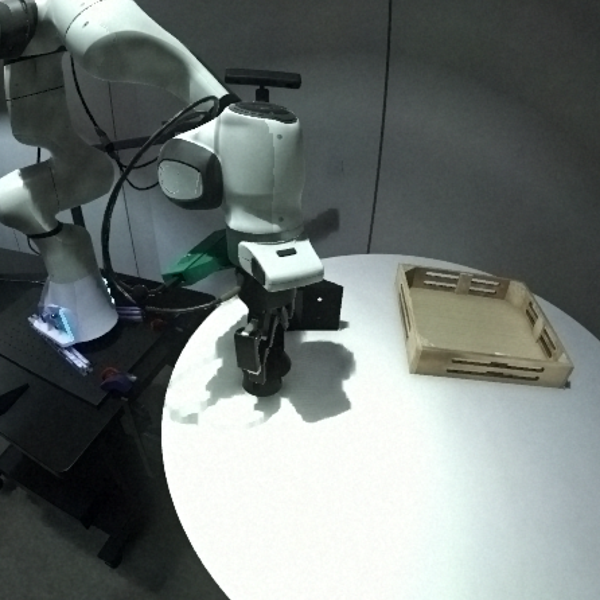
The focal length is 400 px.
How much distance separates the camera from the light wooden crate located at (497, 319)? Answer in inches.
30.3 inches
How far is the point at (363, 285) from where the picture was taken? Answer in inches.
33.3 inches
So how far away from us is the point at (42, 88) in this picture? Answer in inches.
20.3 inches
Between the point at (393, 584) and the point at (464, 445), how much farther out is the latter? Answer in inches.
6.4 inches
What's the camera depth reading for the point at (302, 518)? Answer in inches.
16.2 inches
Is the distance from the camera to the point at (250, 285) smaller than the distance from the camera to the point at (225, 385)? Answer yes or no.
yes
